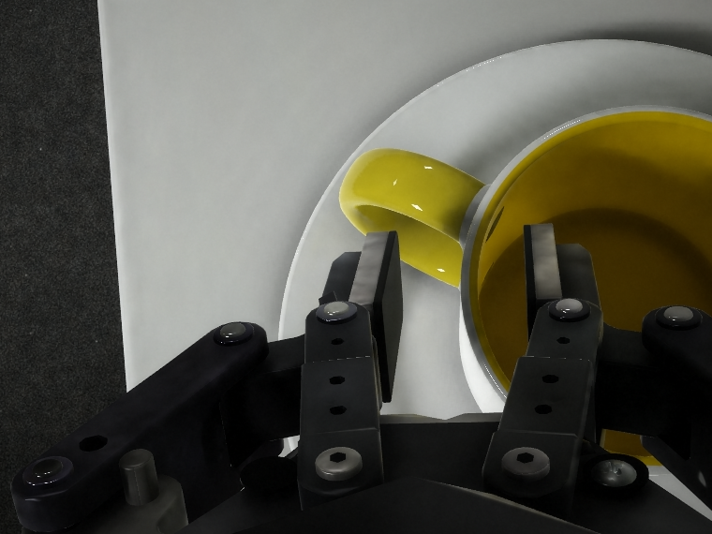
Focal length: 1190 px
how far away is the spot at (x=550, y=462) from the camera in this shot
Round it. Answer in a sentence. -> I'd estimate 0.16 m.
Is the spot at (x=648, y=187) at less than 0.2 m from the camera? -> no
How far off is the spot at (x=63, y=46) from whoever took this picture? Round it. Tell me briefly. -> Depth: 1.37 m.
what's the real distance the spot at (x=63, y=46) to the spot at (x=648, y=187)
Round it. Answer in a sentence. -> They're about 1.15 m apart.
When you look at this photo, can you tell me which of the two, the spot at (x=428, y=289) or the spot at (x=590, y=126), is positioned farther away from the camera that took it? Answer in a sentence. -> The farther one is the spot at (x=428, y=289).
How far does the camera sit from the spot at (x=359, y=183)? Round it. Answer in a sentence. -> It's 0.29 m away.
